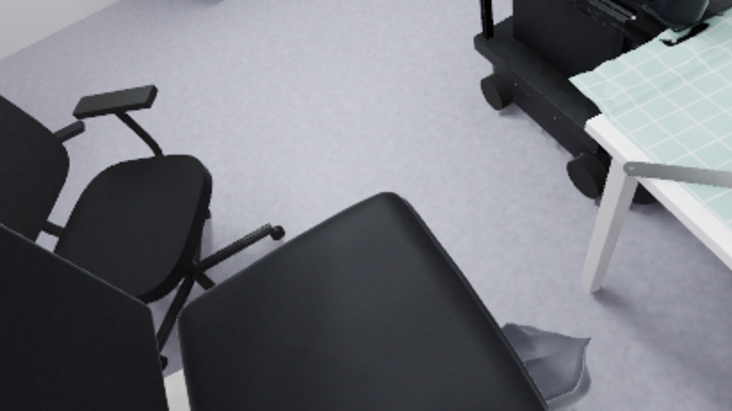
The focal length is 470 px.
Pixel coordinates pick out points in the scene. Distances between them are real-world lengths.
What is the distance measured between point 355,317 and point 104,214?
41.99 inches

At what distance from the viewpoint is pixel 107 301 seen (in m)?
0.651

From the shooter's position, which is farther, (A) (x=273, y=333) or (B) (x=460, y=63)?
(B) (x=460, y=63)

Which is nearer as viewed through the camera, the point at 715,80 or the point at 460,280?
the point at 460,280

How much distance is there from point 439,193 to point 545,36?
0.629 m

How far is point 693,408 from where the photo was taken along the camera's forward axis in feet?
3.965

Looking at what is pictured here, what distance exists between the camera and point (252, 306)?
0.756 m

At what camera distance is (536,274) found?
1472mm

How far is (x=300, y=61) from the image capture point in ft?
7.599

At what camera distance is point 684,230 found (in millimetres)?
1425

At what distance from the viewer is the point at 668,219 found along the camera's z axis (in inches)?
57.19

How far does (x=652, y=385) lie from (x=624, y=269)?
0.317 metres

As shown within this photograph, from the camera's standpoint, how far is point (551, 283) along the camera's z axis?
1.448m

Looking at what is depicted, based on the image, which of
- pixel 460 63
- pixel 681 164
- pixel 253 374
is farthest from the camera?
pixel 460 63

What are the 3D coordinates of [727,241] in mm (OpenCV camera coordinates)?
(503, 47, 668)

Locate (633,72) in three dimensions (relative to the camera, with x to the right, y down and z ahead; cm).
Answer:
(48.4, -24.4, 84.5)

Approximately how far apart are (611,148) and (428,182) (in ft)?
3.184
